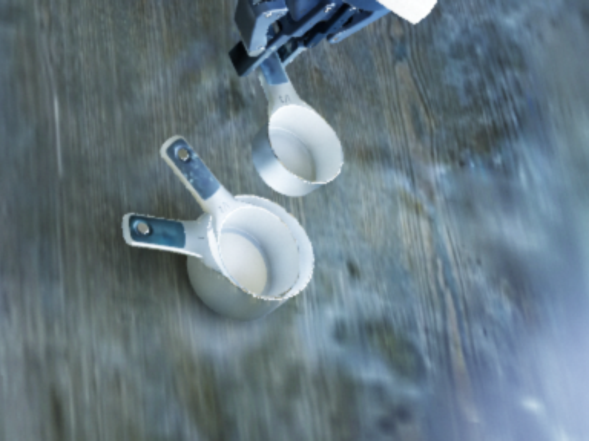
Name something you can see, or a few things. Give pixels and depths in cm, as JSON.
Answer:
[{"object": "large metal measuring cup", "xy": [218, 285], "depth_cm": 121.8}]

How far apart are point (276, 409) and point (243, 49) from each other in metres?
0.261

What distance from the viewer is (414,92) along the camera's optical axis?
4.784 ft

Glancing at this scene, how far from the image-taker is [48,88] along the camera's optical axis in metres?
1.274

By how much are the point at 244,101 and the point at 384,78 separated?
0.486ft

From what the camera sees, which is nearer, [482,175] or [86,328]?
[86,328]

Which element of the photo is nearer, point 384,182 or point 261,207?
point 261,207

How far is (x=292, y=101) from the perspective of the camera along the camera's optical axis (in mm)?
1227

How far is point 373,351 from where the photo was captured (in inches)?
51.00

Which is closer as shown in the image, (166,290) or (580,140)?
(166,290)

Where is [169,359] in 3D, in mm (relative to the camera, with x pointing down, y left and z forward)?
(99, 89, 1205)

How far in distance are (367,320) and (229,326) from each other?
122mm

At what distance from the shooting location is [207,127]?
1.329 meters

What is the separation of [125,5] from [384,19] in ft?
0.827

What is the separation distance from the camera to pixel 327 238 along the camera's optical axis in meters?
1.330

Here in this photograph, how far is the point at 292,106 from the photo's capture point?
122.6cm

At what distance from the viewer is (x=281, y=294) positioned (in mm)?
1234

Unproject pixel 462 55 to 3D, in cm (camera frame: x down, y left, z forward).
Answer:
(-14.6, -14.9, 151.0)
